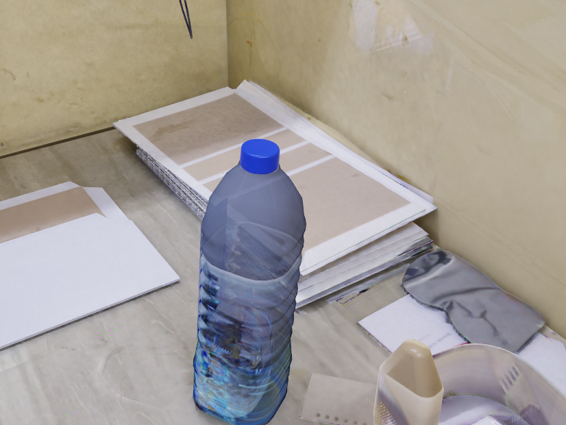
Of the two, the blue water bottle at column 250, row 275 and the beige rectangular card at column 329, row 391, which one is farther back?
the beige rectangular card

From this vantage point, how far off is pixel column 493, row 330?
About 79.1 centimetres.

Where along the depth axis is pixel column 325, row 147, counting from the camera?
Roughly 101.7 centimetres.

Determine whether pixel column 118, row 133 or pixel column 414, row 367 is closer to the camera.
It's pixel column 414, row 367.

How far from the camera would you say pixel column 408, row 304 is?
I'd estimate 83.7 centimetres.

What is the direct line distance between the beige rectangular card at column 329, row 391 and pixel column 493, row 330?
Close to 19.3 centimetres.

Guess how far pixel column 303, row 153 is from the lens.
100.1 centimetres.

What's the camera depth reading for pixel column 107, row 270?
Maybe 86.8 centimetres.

